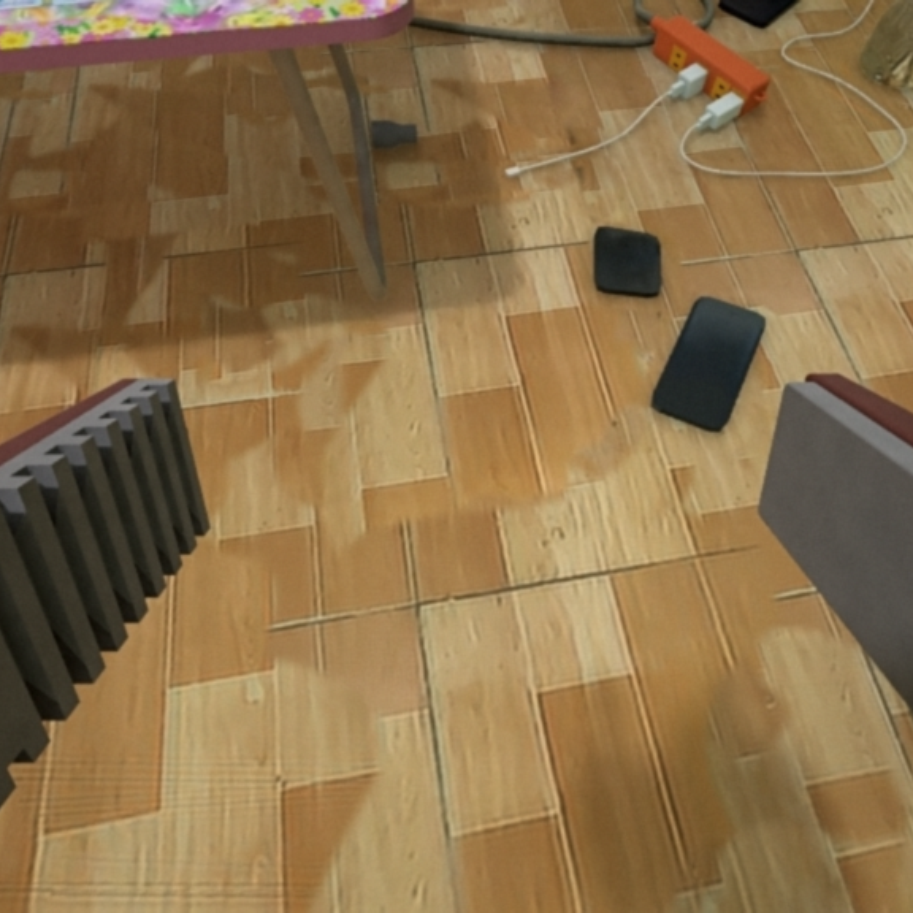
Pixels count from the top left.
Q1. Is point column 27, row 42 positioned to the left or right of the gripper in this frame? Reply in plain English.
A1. I'd say left.

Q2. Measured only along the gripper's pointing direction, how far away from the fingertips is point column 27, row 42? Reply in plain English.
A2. About 13.4 in, forward only.

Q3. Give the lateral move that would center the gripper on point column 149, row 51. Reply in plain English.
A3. Close to 7.5 in to the left.

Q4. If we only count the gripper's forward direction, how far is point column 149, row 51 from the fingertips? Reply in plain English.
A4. That'd be 13.8 in.

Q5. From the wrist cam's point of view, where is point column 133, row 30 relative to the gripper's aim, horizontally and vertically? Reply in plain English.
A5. 7.8 in to the left and 3.9 in up to line up with point column 133, row 30.

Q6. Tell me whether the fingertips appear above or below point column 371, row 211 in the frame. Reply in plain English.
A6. The fingertips appear below point column 371, row 211 in the frame.

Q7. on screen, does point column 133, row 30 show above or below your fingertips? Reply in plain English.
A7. In the frame, point column 133, row 30 is above the fingertips.

